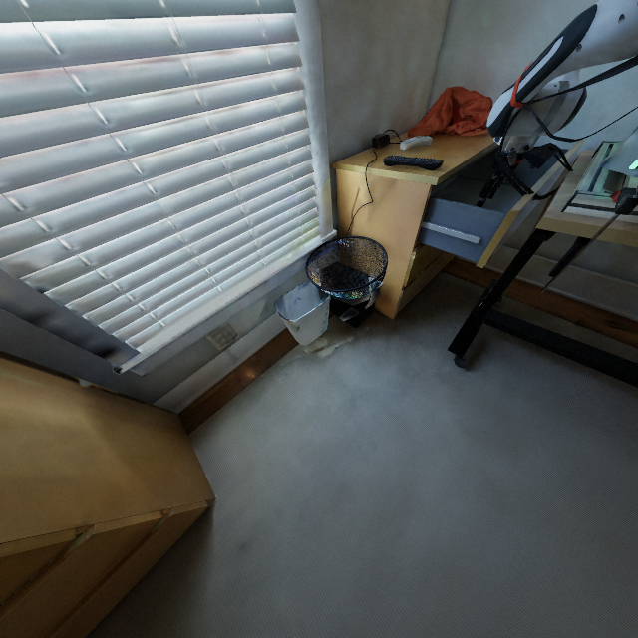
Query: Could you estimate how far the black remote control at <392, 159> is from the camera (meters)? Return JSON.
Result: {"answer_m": 0.739}
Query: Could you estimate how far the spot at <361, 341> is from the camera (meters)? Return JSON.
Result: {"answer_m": 1.168}
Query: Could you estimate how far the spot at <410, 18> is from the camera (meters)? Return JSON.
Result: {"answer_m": 0.831}
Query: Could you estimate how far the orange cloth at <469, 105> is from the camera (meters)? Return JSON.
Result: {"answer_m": 0.896}
